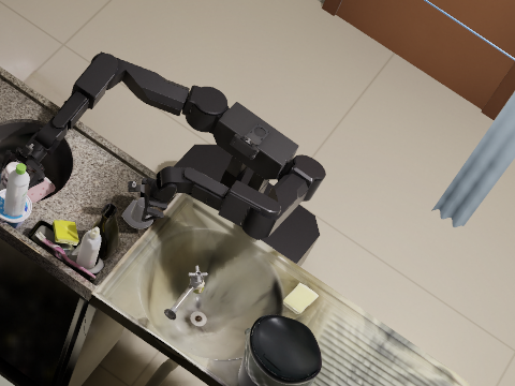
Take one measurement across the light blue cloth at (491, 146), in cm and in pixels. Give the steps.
True span ≈ 9.3 cm
Edges: (480, 139), (512, 161)
Apparent span = sqrt((512 - 480)^2 + (161 - 139)^2) = 39 px
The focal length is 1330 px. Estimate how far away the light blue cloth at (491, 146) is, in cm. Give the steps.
Depth = focal length * true span / apparent span = 1330 * 9.3 / 39 = 317.2 cm
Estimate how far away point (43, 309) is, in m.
4.803
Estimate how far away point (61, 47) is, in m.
5.628
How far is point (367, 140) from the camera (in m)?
5.753
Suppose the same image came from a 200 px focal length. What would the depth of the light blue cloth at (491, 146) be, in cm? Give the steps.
Depth = focal length * true span / apparent span = 200 * 9.3 / 39 = 47.7 cm
